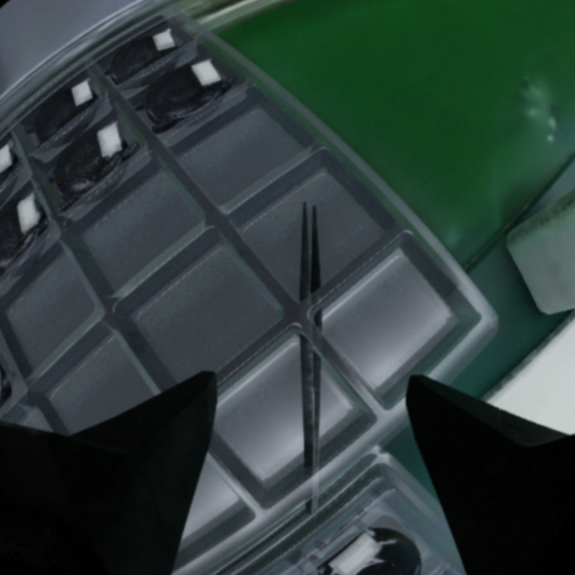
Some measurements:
**Question:** What is the distance between the camera and the white dispenser bottle at 567,249? Say it as you would aloud.
**Answer:** one hundred thirty-two millimetres

**Question:** Is point 446,423 nearer to the point the photo was taken from than the tweezers at 310,437?
**Answer:** yes

**Question:** Estimate depth: the watch at 389,552. Say it as you would aloud.
**Answer:** one hundred fifteen millimetres

**Question:** Say which is more distant from the camera: point 567,71 or point 78,30.
**Answer:** point 567,71

**Question:** Estimate the distance between the camera and point 521,174. Say it as you would aloud.
**Answer:** two hundred millimetres

**Question:** Depth-wise, point 32,82 or point 559,253: which comes first?
**Answer:** point 559,253

**Question:** Estimate the distance between the camera and point 521,109. Say it as you would aloud.
**Answer:** two hundred fourteen millimetres

**Question:** Say how far the tweezers at 310,437 is from the white dispenser bottle at 567,249. Say it as you would aloud.
**Answer:** one hundred forty-three millimetres

